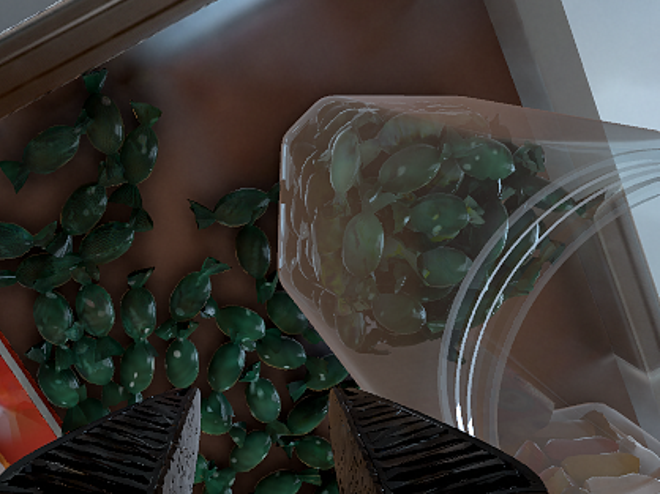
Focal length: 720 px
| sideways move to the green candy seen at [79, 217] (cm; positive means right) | -8 |
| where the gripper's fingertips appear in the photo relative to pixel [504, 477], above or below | above |
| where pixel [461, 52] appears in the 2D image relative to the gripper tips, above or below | above |
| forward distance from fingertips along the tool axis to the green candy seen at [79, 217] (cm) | 17 |
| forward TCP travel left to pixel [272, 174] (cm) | 21 |
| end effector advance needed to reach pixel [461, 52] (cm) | 23 |
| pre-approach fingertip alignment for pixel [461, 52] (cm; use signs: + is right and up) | [10, 6] |
